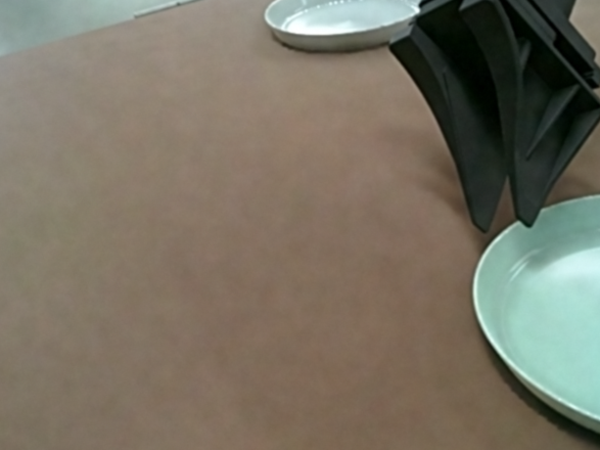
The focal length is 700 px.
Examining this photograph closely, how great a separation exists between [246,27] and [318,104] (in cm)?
25.1

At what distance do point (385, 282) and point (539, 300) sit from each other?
8.7 cm

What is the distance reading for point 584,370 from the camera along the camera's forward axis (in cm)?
33.2

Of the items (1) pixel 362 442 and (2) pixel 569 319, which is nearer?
(1) pixel 362 442

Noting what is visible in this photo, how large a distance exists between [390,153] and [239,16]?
412mm

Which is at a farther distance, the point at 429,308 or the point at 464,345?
the point at 429,308

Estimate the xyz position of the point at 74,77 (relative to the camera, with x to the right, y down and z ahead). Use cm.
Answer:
(-24.7, -16.1, 77.7)

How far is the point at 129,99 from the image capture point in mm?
703

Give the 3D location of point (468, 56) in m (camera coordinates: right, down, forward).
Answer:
(0.097, -0.096, 0.405)

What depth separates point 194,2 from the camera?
94.8 centimetres

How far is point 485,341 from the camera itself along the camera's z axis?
1.192 feet

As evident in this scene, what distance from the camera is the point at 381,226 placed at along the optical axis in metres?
0.463

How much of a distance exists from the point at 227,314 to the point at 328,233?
9.5cm

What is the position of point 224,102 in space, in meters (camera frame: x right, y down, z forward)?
(-0.071, -0.114, 0.664)

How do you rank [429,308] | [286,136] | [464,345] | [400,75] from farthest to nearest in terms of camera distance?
[400,75]
[286,136]
[429,308]
[464,345]

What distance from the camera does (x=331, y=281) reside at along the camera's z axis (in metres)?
0.422

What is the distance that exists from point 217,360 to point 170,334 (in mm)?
39

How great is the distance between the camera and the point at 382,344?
0.372 m

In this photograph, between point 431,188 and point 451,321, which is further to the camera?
point 431,188

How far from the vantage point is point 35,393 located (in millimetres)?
378

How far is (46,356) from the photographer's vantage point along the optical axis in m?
0.401

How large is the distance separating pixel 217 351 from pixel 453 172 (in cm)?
22.6

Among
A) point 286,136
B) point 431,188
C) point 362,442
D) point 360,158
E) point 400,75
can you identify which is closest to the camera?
point 362,442
